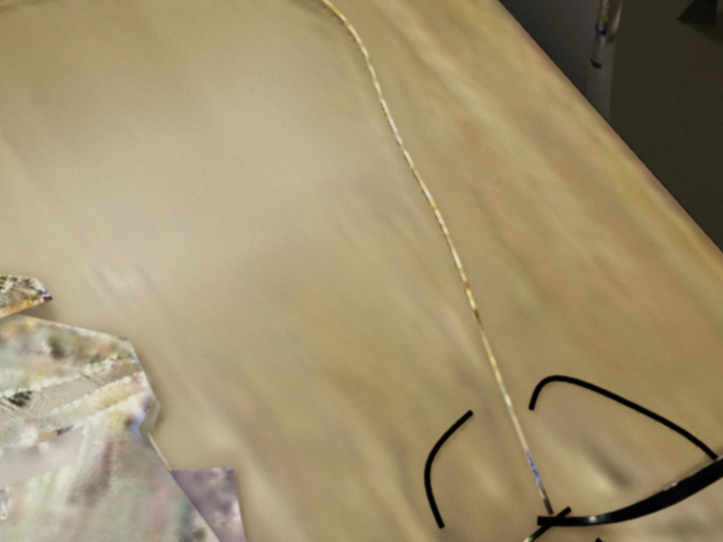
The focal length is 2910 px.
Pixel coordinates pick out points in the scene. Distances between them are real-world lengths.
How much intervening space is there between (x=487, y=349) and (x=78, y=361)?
248mm

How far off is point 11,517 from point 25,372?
0.10 m

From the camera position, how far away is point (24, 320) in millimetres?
1782

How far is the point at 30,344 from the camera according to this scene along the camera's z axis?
5.820 ft

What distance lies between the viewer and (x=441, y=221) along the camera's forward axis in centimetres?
181.6

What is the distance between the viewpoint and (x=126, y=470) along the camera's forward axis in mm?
1726

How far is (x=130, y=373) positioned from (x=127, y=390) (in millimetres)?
11

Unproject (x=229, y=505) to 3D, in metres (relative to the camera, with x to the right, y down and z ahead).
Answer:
(-0.078, 0.138, 1.714)

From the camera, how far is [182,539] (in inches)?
66.77

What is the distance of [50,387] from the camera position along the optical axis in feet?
5.78

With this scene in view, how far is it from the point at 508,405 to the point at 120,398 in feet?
0.76

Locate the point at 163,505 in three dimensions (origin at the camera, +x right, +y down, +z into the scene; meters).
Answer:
(-0.116, 0.138, 1.709)

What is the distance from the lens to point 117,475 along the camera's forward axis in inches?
67.95

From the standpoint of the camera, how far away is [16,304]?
1.78m

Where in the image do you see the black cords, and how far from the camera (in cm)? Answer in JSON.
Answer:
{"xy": [704, 476], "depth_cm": 168.4}
